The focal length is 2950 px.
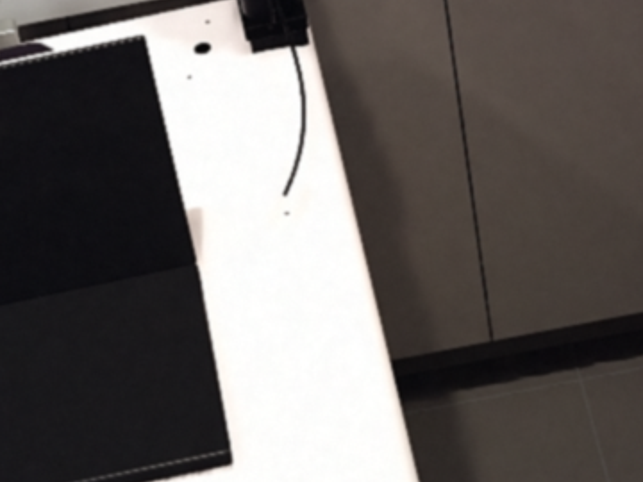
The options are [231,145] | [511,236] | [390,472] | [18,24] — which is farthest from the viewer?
[511,236]

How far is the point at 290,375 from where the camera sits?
2763mm

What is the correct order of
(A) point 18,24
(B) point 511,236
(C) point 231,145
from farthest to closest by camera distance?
(B) point 511,236 → (A) point 18,24 → (C) point 231,145

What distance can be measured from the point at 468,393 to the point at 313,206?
2.983 feet

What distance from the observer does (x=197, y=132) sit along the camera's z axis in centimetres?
303.1

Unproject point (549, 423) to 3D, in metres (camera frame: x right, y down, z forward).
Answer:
(0.288, 0.232, 3.729)

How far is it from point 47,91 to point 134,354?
0.858 ft

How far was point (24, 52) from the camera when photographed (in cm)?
316.7

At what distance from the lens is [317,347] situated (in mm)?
2785

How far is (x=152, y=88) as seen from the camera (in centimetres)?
276.6

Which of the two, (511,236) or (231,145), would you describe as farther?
(511,236)

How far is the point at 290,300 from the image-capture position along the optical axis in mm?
2835

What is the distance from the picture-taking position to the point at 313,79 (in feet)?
10.088

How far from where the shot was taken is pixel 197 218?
2.937 meters

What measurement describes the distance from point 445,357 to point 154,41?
0.829 meters

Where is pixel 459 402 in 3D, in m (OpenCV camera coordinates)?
(0.177, 0.207, 3.775)

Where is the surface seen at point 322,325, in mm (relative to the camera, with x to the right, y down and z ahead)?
(1, 81, 2804)

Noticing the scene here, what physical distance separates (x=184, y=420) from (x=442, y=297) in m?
0.965

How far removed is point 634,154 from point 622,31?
7.70 inches

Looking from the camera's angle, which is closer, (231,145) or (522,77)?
(231,145)

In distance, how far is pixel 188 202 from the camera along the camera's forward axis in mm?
2956

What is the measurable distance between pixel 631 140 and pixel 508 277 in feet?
0.825
